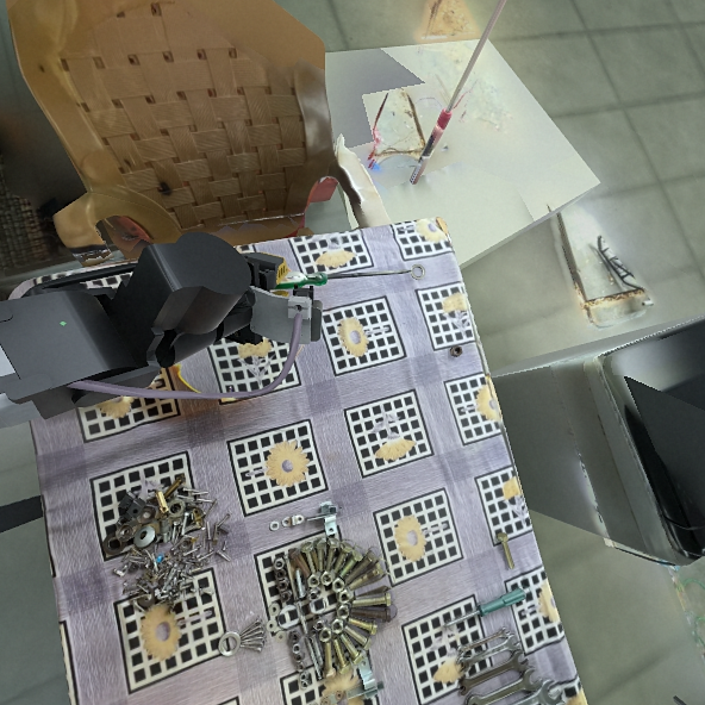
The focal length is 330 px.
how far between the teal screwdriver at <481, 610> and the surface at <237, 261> 623 mm
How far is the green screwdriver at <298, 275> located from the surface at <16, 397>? 303 mm
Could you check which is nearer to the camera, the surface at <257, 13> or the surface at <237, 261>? the surface at <237, 261>
